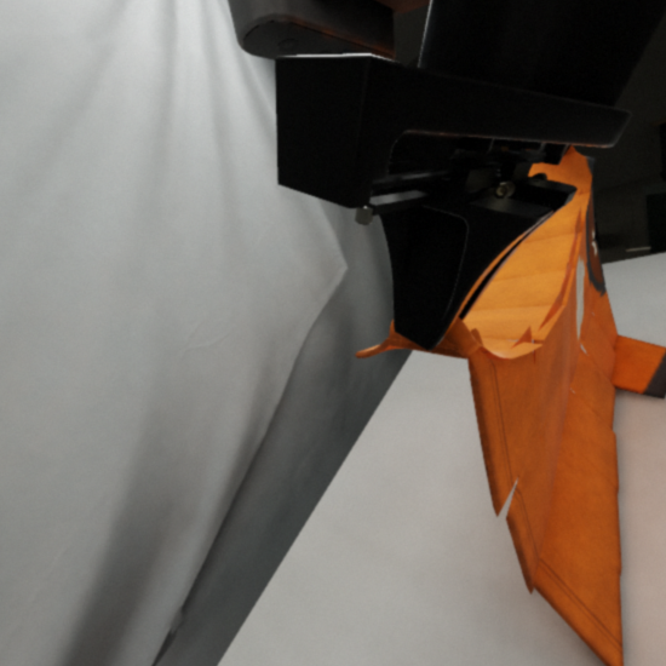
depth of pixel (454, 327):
127 mm
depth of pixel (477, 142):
73 mm
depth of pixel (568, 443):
289 mm
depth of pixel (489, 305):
272 mm
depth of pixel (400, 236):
108 mm
